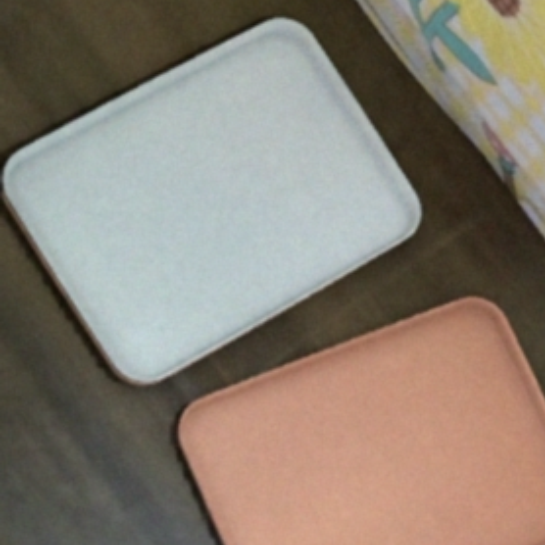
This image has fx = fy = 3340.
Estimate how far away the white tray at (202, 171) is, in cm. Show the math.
True size ≈ 21.6 cm
Edges: (146, 82), (278, 312)
Size in pixels = √((278 − 146)² + (312 − 82)²) = 265 px
Depth = focal length × true size ÷ size in pixels = 3340 × 21.6 ÷ 265 = 272.2 cm
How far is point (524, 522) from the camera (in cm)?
271.0
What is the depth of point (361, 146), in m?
2.77
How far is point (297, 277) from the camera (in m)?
2.71
